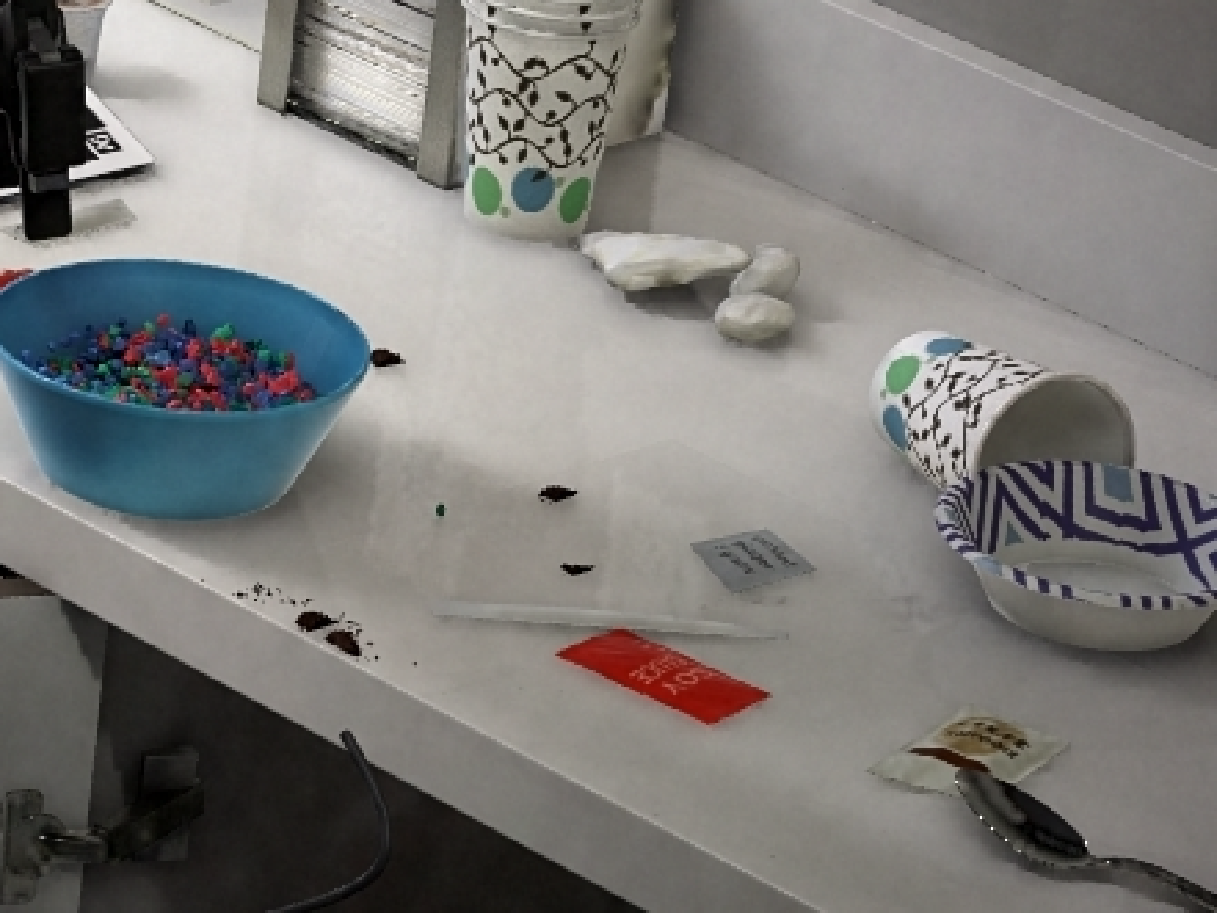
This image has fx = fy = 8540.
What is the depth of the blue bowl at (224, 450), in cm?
381.7
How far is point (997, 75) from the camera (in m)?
4.148
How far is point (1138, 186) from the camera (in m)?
4.095
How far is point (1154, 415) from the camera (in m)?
4.036
